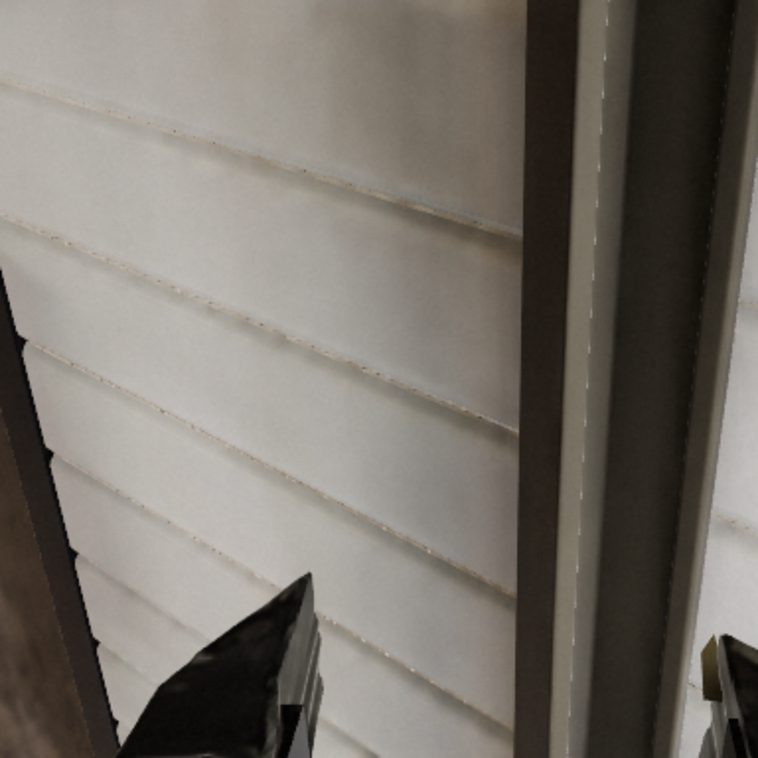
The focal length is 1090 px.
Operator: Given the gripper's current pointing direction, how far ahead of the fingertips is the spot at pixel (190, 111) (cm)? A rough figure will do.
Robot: 10
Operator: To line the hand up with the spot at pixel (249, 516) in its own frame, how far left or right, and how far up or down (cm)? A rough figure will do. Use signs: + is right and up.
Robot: -4, -6
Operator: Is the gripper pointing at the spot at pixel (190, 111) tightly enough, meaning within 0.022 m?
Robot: No
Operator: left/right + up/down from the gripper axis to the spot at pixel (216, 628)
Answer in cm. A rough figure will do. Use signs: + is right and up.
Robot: -6, -10
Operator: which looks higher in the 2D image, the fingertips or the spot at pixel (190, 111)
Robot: The spot at pixel (190, 111)
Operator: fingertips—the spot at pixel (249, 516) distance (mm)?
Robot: 121
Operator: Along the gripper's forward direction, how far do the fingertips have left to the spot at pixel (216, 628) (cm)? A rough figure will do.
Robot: 10
